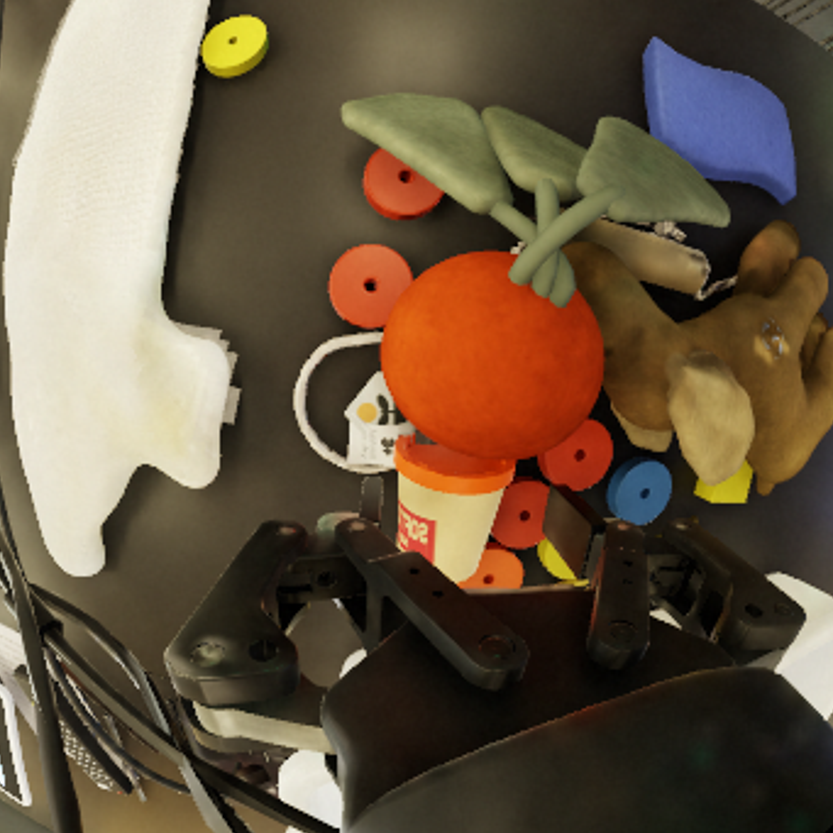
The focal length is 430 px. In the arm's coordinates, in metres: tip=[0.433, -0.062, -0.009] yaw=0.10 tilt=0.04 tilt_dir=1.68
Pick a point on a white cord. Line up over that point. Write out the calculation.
White cord: pixel (362, 340)
Where the gripper would land: (453, 471)
Error right in the picture ≈ -0.044 m
Error up in the picture ≈ 0.058 m
Picture right, in the arm's axes = (cos(yaw), sin(yaw)) = (cos(0.10), sin(0.10)) = (0.995, 0.100)
Picture up, in the arm's axes = (-sin(yaw), cos(yaw)) = (-0.100, 0.995)
Move = error right × picture right + error up × picture up = -0.044 × (0.995, 0.100) + 0.058 × (-0.100, 0.995) = (-0.050, 0.053) m
New position = tip + move = (0.433, -0.062) + (-0.050, 0.053) = (0.383, -0.009) m
Distance to move = √((-0.050)² + 0.053²) = 0.073 m
Lined up before moving (within 0.02 m)? 0.073 ≥ 0.02, so no
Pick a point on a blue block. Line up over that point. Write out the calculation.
Blue block: pixel (741, 135)
Where the gripper would land: (453, 471)
Error right in the picture ≈ 0.156 m
Error up in the picture ≈ 0.193 m
Picture right, in the arm's axes = (cos(yaw), sin(yaw)) = (cos(0.10), sin(0.10)) = (0.995, 0.100)
Picture up, in the arm's axes = (-sin(yaw), cos(yaw)) = (-0.100, 0.995)
Move = error right × picture right + error up × picture up = 0.156 × (0.995, 0.100) + 0.193 × (-0.100, 0.995) = (0.136, 0.208) m
New position = tip + move = (0.433, -0.062) + (0.136, 0.208) = (0.569, 0.146) m
Distance to move = √(0.136² + 0.208²) = 0.249 m
Lined up before moving (within 0.02 m)? 0.249 ≥ 0.02, so no
